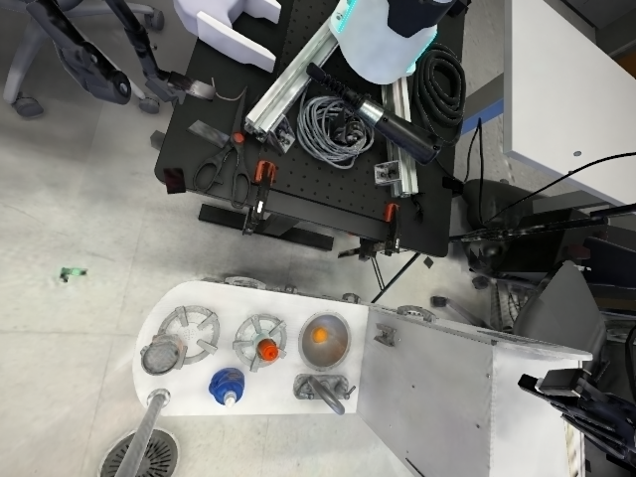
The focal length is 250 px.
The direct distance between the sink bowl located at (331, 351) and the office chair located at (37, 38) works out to 1352 millimeters.
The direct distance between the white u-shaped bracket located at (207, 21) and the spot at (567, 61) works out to 1090 millimeters.
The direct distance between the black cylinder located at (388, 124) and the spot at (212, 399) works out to 714 millimeters.
